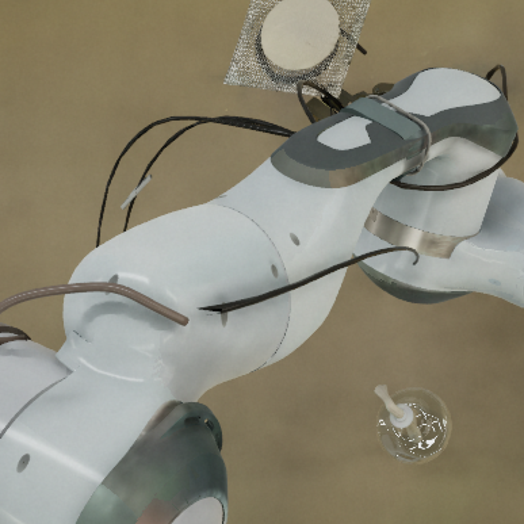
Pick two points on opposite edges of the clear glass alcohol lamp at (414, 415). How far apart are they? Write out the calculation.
True span ≈ 7.4 cm
Opposite edges: (414, 387), (414, 464)
Apparent span = 464 − 387 = 77 px
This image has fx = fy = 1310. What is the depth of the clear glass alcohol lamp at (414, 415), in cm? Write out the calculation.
Distance = focal length × true span ÷ apparent span = 1310 × 7.4 ÷ 77 = 125.9 cm
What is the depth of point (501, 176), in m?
1.089
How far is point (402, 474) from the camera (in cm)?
131.9
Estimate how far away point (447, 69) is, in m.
1.009
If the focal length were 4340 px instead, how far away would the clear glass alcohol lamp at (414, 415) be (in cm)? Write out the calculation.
Distance = focal length × true span ÷ apparent span = 4340 × 7.4 ÷ 77 = 417.1 cm
